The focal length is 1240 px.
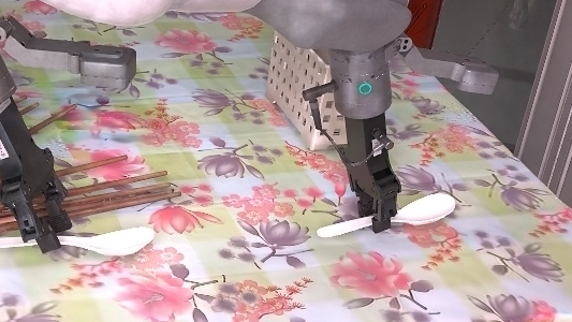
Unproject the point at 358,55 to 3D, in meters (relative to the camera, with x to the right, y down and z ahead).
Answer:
(0.068, -0.099, 1.160)

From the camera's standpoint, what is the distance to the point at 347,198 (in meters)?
1.363

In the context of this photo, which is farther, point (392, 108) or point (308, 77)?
point (392, 108)

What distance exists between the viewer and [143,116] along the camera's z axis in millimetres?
1454

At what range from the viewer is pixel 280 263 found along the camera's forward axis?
4.036 ft

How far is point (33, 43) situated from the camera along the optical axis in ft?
3.588

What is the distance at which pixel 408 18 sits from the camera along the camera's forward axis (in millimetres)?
1124

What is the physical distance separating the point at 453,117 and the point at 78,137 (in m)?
0.488

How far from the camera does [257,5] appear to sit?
101.0 cm

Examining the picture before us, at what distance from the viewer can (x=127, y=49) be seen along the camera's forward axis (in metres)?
1.098

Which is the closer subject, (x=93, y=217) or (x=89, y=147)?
(x=93, y=217)

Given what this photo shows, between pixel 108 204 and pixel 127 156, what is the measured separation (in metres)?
0.107

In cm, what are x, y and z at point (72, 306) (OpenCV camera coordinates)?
(-19.4, 13.2, 111.6)

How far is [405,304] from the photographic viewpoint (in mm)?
1205

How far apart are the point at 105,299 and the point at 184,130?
0.350 m

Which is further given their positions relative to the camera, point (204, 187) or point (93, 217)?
point (204, 187)

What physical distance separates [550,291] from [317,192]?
272mm
